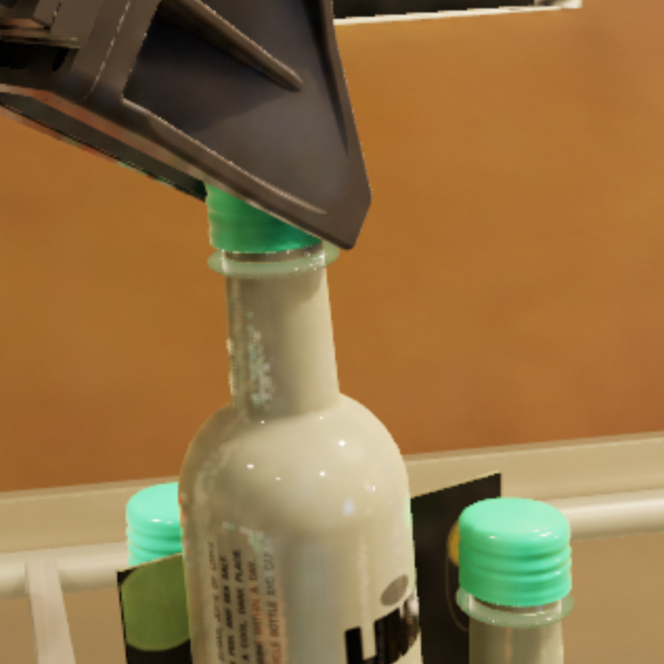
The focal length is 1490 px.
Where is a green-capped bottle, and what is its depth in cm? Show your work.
Pixel: (271, 489)
Endpoints: (178, 507), (408, 489)
Size in the image = sqrt((408 - 178)^2 + (507 - 489)^2) = 231 px
Real size ≈ 4.7 cm
Depth = focal length * real size / size in the image = 1490 * 4.7 / 231 = 30.3 cm
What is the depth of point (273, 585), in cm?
29.0
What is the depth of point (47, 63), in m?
0.240
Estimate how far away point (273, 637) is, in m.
0.292
